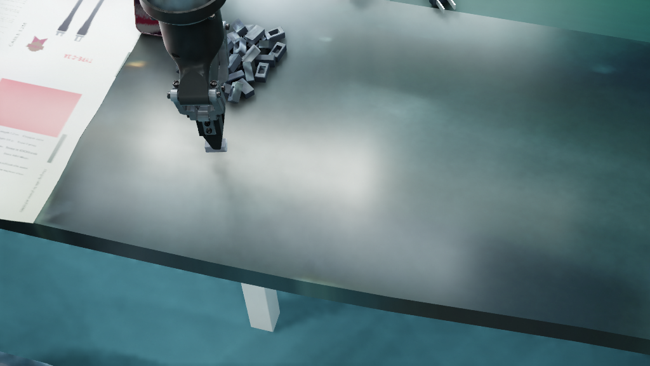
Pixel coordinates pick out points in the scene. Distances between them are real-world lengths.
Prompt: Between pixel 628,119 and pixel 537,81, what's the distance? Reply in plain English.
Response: It comes to 93mm.

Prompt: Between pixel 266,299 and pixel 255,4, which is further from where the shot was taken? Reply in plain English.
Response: Pixel 266,299 is the farther one.

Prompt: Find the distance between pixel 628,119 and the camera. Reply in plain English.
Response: 907mm or so.

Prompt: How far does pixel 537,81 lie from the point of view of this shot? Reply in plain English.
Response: Approximately 941mm.

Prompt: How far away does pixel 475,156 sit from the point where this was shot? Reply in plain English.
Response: Maybe 890mm.

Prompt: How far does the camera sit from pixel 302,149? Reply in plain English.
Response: It's 905mm away.

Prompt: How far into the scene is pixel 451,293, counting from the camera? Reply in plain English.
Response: 807mm, roughly.

